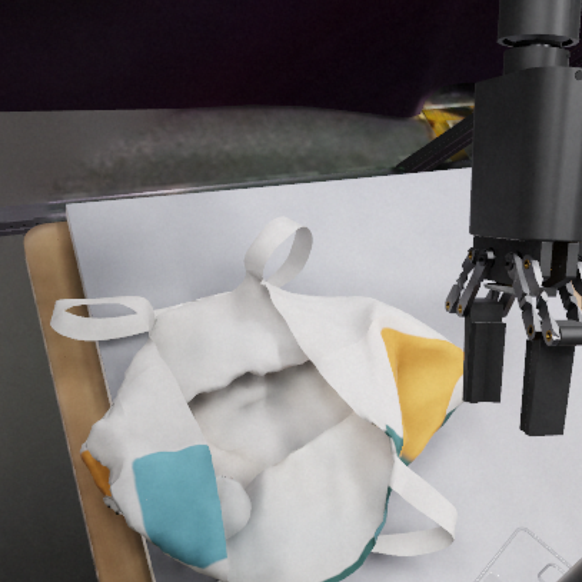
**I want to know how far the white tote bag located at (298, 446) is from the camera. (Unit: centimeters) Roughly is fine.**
77 centimeters

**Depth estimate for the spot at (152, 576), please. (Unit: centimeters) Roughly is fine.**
68 centimeters

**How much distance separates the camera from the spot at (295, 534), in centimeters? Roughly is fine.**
68 centimeters

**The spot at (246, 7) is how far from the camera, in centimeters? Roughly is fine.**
187 centimeters

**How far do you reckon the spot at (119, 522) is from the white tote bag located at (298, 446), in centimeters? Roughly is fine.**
16 centimeters

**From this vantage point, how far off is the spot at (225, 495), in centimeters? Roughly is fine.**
69 centimeters

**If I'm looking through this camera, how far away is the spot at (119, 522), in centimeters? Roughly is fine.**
72 centimeters

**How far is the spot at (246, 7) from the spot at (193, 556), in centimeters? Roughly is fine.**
147 centimeters

